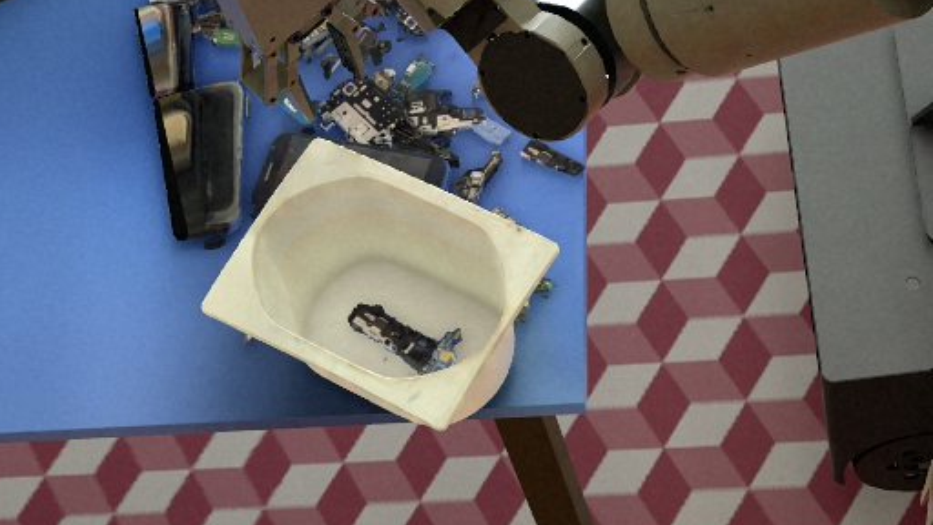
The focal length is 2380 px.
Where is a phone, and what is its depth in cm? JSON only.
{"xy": [186, 155], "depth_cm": 182.3}
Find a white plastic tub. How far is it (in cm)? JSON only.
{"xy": [297, 285], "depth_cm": 172.6}
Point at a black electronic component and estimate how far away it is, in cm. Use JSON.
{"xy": [427, 352], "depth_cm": 169.9}
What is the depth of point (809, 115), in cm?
224.7
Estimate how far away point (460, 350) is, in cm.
169.9
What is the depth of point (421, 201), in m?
1.646
